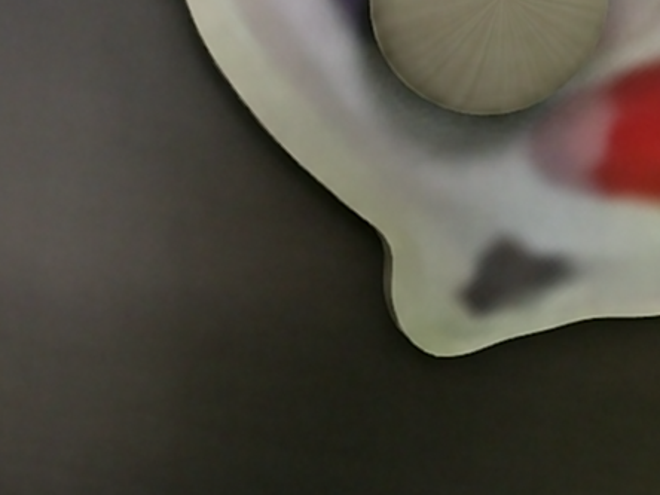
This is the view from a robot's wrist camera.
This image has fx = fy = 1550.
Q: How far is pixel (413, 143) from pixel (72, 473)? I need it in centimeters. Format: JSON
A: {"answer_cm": 3.1}
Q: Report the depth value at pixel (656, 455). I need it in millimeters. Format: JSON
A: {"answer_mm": 104}
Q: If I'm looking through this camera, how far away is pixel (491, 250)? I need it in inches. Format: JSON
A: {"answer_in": 3.8}
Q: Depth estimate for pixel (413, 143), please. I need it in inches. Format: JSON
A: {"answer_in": 3.8}
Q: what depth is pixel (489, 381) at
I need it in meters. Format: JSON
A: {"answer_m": 0.102}
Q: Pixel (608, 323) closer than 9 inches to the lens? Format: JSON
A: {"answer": true}
